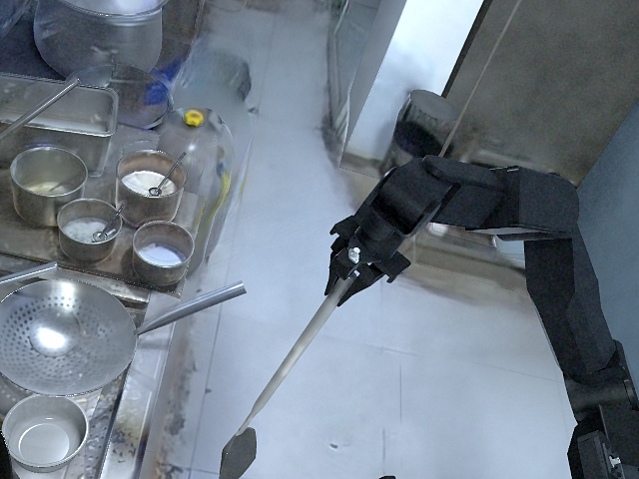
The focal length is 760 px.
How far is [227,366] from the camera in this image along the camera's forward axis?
2524mm

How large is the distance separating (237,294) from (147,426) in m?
0.311

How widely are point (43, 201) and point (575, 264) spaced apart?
1.093 meters

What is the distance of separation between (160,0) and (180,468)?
154.7cm

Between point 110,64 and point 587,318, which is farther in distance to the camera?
point 110,64

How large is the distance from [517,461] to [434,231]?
0.903 meters

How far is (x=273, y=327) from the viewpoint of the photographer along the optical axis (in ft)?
8.819

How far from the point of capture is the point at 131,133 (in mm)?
2009

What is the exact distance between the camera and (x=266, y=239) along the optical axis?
117.10 inches

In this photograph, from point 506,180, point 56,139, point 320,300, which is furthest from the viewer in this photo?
point 320,300

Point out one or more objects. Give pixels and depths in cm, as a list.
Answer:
- steel wok spatula (235,461): 124.9 cm
- perforated steel strainer (64,332): 156.7 cm
- small steel pot (78,222): 171.7 cm

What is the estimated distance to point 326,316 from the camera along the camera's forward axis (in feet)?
3.412

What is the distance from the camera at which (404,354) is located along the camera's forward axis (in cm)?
277.3

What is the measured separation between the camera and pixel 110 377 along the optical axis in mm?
1467

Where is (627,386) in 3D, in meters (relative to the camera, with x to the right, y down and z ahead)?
(0.493, 0.236, 1.224)

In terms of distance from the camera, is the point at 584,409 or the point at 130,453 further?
the point at 130,453

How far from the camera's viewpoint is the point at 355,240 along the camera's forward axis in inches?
37.66

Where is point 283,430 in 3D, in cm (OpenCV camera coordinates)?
(-11.5, 60.5, 242.0)
